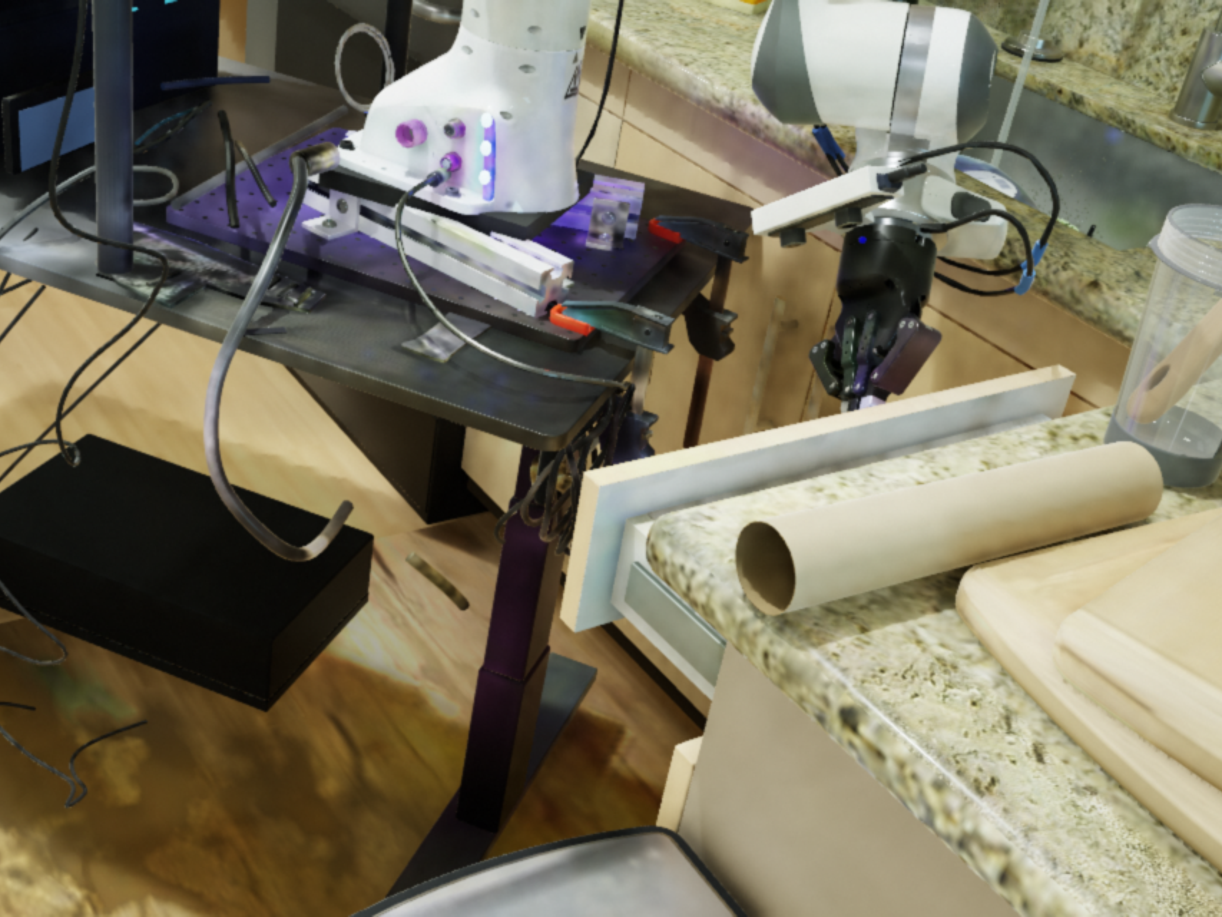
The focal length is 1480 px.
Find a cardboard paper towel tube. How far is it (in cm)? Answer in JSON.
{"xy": [963, 535], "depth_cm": 78.5}
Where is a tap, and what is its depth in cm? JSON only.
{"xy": [1205, 83], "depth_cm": 169.8}
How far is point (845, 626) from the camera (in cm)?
75.8
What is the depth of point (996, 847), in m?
0.65
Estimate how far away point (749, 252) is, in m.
1.63
